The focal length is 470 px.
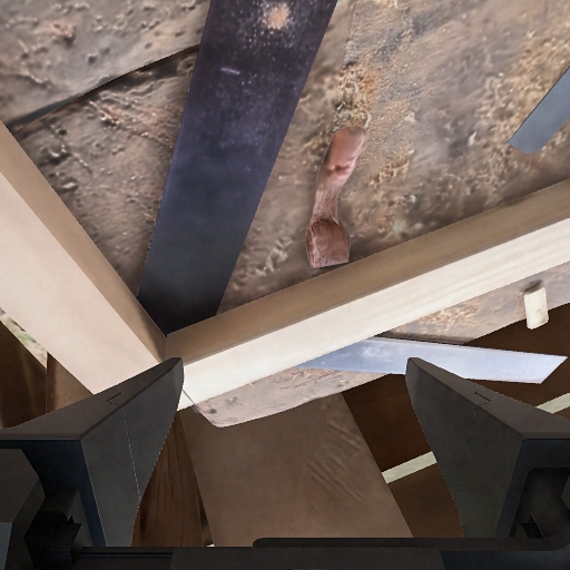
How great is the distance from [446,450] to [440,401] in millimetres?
15

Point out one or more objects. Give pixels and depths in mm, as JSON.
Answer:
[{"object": "reddish-brown bark chip", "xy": [351, 147], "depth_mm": 230}, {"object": "dark flat metal strip", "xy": [185, 291], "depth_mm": 285}]

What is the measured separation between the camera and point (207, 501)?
1047mm

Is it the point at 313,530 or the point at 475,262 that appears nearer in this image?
the point at 475,262

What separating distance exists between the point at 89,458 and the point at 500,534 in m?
0.106

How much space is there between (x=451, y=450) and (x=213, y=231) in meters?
0.170

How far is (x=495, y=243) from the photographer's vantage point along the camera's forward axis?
277 millimetres

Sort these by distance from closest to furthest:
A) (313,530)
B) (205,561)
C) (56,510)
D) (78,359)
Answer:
(205,561)
(56,510)
(78,359)
(313,530)

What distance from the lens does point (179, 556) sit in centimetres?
8.4

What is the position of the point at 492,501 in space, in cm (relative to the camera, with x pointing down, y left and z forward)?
(5.6, -5.4, 12.2)

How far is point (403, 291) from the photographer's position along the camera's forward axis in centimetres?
28.2

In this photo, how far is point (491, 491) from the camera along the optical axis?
0.401 feet

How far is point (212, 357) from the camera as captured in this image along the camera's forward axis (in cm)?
28.2

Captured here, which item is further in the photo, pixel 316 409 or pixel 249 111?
pixel 316 409

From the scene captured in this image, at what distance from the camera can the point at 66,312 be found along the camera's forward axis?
0.236 metres

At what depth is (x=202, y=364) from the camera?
0.284m

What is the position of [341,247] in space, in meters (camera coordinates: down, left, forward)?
(-0.022, -0.034, 0.280)

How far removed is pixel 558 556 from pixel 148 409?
0.112 m
